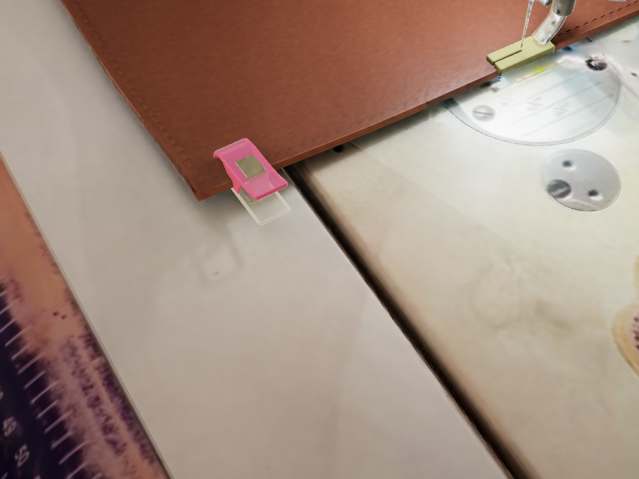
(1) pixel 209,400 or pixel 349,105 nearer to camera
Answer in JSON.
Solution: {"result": "pixel 209,400"}
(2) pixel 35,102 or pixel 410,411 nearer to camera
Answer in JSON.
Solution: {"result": "pixel 410,411"}
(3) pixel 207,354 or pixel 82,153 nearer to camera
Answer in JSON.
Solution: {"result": "pixel 207,354"}
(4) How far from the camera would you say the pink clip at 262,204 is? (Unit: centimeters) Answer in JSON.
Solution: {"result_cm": 28.1}
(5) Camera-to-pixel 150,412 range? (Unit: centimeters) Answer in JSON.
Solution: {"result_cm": 25.2}
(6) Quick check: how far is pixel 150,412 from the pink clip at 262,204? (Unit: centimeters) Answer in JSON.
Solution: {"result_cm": 6.8}
